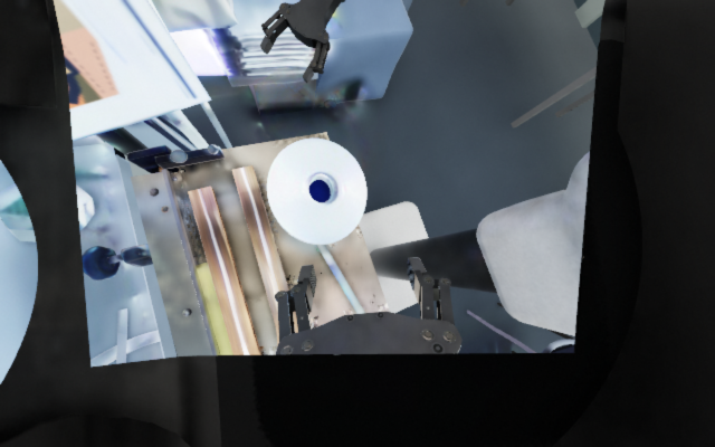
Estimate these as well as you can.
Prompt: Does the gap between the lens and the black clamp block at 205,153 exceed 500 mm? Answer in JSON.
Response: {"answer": false}

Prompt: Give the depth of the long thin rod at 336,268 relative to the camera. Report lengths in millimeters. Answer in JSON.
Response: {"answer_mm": 383}

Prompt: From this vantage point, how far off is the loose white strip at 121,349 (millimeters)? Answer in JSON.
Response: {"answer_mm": 471}

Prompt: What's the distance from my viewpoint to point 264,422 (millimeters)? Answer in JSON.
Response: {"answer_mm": 18}

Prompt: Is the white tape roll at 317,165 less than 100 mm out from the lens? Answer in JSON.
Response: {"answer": false}

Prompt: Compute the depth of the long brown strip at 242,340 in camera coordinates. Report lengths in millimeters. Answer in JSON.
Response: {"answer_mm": 331}

